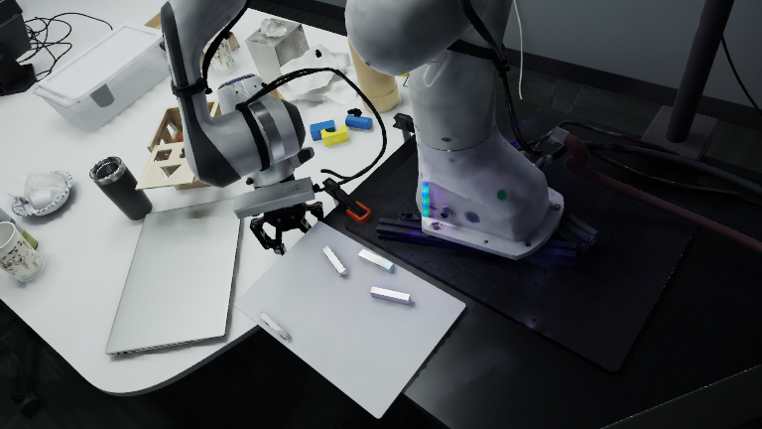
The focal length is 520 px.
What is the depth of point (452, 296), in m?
0.747
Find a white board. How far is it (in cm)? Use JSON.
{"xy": [377, 360], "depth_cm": 69.5}
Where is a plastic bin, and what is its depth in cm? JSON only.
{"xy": [150, 71], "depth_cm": 153.6}
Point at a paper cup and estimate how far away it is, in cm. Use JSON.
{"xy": [15, 253], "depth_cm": 107.7}
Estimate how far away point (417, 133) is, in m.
0.702
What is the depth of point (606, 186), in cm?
75.7
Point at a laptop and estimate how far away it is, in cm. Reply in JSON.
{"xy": [200, 240], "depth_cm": 108.6}
